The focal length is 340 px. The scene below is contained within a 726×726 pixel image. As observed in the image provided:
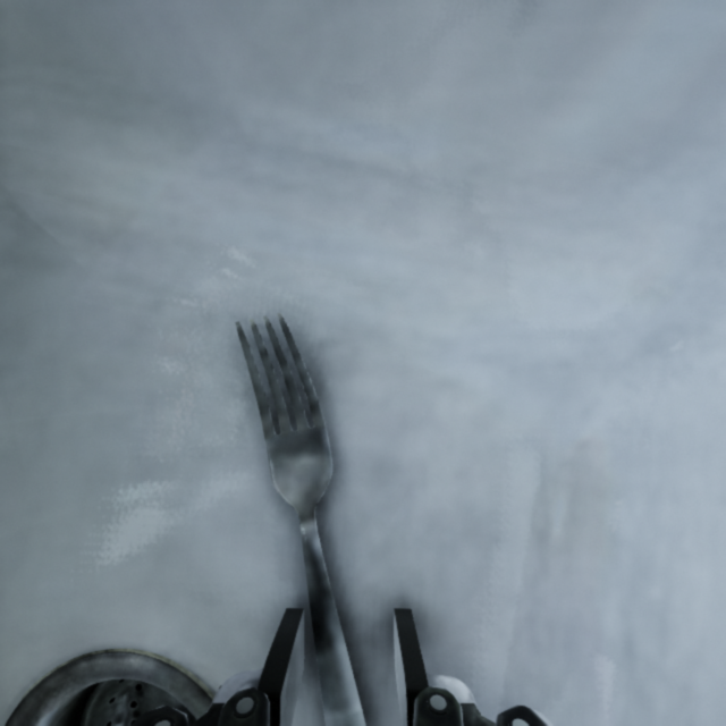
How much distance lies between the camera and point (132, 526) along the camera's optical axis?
0.464 feet

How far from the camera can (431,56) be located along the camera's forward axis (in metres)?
0.075

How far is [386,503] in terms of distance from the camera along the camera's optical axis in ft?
0.448

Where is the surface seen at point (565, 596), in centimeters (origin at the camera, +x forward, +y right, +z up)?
(12.6, 7.5, -8.7)

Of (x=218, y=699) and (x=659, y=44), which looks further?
(x=218, y=699)

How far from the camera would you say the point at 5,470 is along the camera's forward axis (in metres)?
0.146

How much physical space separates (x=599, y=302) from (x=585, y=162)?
0.053 meters

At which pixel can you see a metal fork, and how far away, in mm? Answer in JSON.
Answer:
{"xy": [301, 489], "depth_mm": 134}

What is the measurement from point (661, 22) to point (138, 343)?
0.183 m

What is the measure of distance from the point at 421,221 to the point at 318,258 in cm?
4.3

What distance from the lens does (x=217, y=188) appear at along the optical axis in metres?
0.126

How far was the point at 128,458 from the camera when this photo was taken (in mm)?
144

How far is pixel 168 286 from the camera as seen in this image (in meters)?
0.148

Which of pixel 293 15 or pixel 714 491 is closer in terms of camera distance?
pixel 293 15

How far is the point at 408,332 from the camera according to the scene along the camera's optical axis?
14.0 centimetres

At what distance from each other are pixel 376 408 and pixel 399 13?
0.115 meters

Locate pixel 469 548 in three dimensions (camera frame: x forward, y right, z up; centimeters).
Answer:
(13.3, 4.2, -7.3)
